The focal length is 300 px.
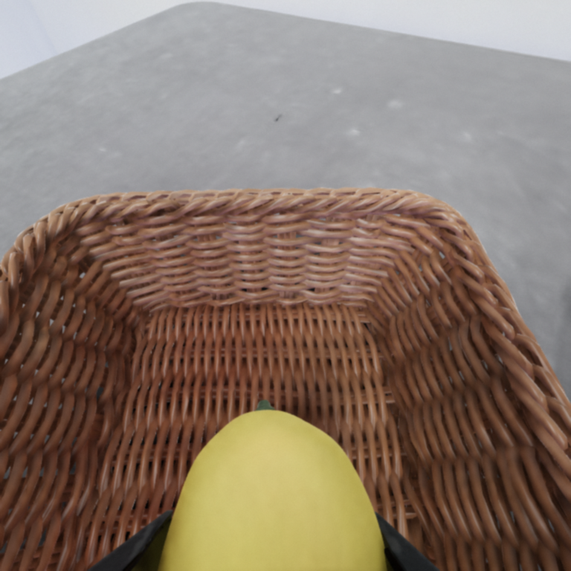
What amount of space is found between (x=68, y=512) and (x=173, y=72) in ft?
1.40

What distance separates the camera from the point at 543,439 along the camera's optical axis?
84 millimetres

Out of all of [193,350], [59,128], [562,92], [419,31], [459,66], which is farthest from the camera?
[419,31]

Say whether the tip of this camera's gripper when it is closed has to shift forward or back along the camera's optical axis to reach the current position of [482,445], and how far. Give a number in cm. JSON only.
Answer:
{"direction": "forward", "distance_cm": 1.9}

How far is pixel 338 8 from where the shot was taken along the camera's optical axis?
43.9 cm

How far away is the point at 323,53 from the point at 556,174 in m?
0.30

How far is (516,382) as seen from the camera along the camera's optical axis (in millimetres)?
94

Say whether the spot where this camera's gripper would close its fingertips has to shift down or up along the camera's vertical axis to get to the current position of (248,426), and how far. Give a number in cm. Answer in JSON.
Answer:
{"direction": "up", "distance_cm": 3.0}

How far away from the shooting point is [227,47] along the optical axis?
0.40 m

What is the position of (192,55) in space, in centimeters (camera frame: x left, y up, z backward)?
(12.1, 29.9, -38.9)

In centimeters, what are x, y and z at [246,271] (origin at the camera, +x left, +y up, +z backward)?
(2.0, 0.7, -15.7)

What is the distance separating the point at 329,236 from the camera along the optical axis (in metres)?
0.15

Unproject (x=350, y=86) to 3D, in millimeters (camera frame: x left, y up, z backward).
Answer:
(-72, 221, -334)

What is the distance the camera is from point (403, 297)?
0.473 ft

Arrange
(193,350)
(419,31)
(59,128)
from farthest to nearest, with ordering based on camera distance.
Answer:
(419,31), (59,128), (193,350)

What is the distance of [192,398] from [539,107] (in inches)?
16.22

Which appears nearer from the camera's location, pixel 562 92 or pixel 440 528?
pixel 440 528

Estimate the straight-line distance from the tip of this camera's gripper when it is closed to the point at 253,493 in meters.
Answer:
0.03

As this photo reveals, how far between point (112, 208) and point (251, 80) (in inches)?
11.59

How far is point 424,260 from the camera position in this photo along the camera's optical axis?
0.450ft

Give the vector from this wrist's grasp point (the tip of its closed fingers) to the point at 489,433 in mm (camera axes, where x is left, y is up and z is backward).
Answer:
(-73, 17, -22)

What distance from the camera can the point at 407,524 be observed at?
0.371 ft

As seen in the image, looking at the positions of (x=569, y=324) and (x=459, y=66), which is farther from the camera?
(x=459, y=66)

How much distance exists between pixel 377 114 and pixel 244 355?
0.914 feet

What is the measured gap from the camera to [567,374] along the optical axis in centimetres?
15.4

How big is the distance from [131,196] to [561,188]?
304mm
